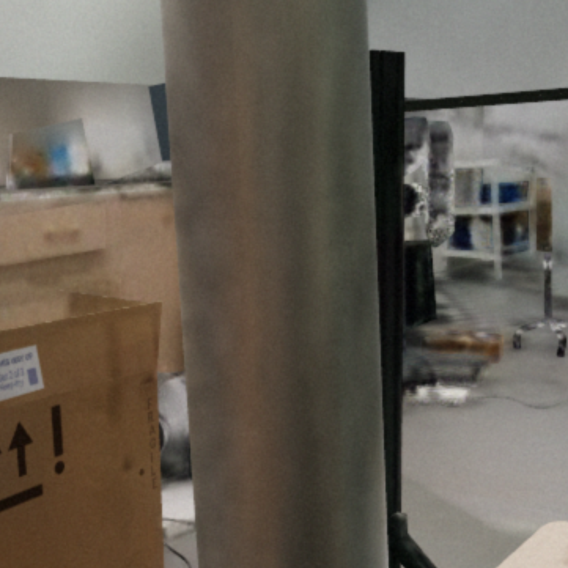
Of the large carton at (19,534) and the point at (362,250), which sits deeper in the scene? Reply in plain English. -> The large carton at (19,534) is more distant.
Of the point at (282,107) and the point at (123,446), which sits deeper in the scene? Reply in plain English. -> The point at (123,446) is more distant.
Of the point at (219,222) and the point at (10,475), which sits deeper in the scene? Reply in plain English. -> The point at (10,475) is more distant.
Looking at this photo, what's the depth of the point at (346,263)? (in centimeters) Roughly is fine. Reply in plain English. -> Close to 8 cm.
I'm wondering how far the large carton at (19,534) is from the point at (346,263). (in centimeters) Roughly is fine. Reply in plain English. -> It comes to 176 cm.
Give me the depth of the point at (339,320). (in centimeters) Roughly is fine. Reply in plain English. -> 8 cm, roughly.
